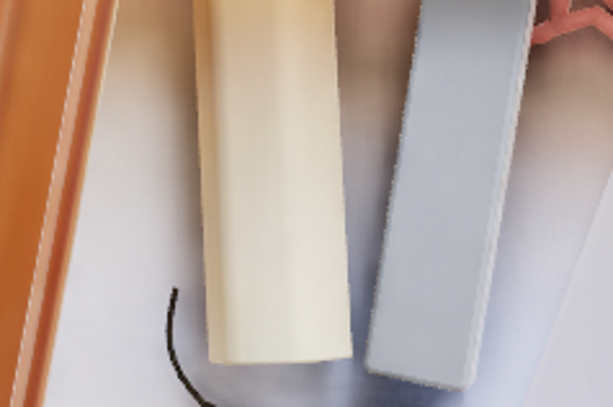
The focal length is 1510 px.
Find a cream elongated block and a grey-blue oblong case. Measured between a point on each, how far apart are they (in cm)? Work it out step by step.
Cream elongated block: at (258, 19), depth ≈ 36.1 cm
Grey-blue oblong case: at (472, 47), depth ≈ 36.3 cm
Gap across the image ≈ 5.2 cm
Depth gap = 36.3 − 36.1 = 0.2 cm
Distance = √(gap across the image² + depth gap²) = √(5.2² + 0.2²) = 5.2 cm
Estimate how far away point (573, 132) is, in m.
0.374
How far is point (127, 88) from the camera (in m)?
0.404
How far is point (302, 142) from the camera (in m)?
0.359
